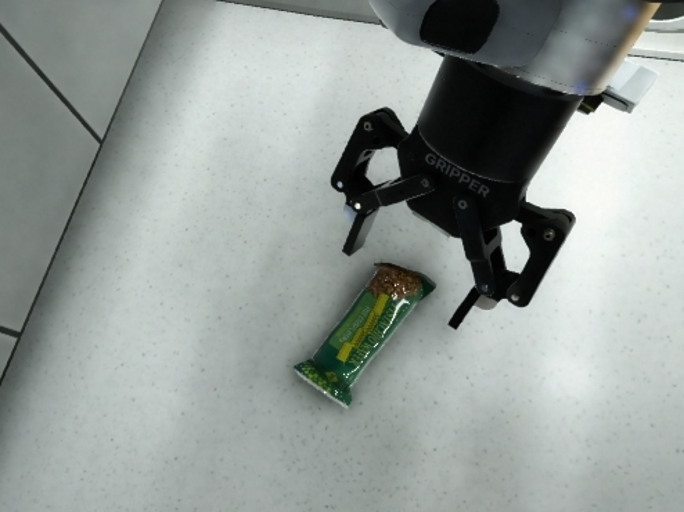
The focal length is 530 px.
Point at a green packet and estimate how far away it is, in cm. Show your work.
Position in the image: (344, 356)
Endpoints: (318, 390), (407, 269)
Size in pixels = √((407 − 318)² + (390 − 269)²) = 150 px
Physical size ≈ 12.7 cm
Depth = focal length × physical size ÷ size in pixels = 530 × 12.7 ÷ 150 = 44.9 cm
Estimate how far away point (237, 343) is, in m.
0.461
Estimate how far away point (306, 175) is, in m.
0.505
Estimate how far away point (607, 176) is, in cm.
47.4
